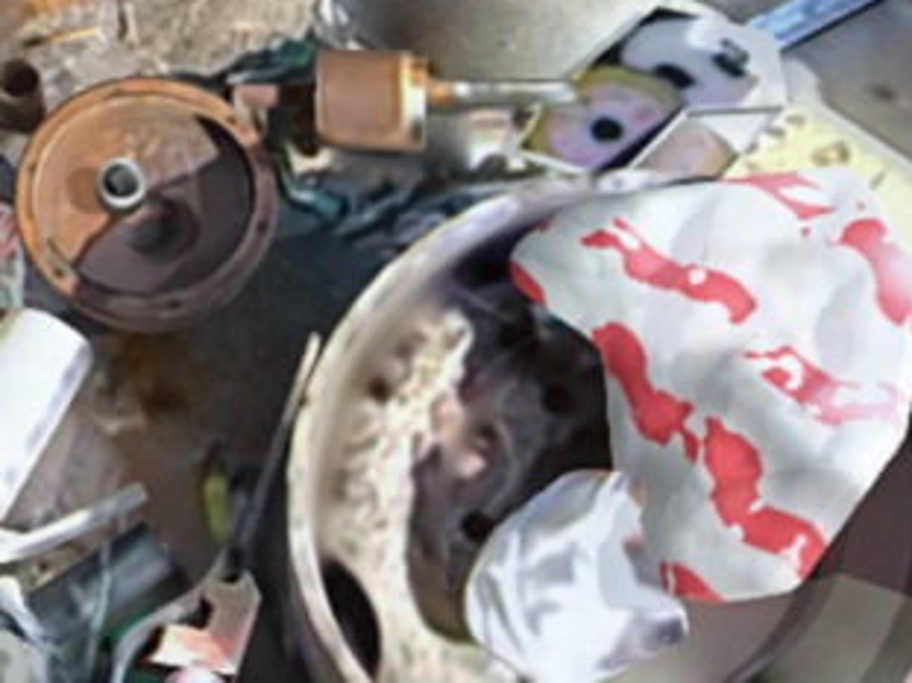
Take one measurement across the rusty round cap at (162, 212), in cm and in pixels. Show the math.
Real size ~ 15.9 cm
Edge pixels: (41, 121), (248, 276)
Apparent size = sqrt((248 - 41)**2 + (276 - 121)**2) = 259 px
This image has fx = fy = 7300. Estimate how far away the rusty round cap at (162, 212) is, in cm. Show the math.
Depth = focal length * real size / apparent size = 7300 * 15.9 / 259 = 448.1 cm
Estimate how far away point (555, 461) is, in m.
4.204
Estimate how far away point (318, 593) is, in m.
4.105
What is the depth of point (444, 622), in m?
4.134
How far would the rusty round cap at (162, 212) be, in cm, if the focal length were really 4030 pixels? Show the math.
Depth = focal length * real size / apparent size = 4030 * 15.9 / 259 = 247.4 cm
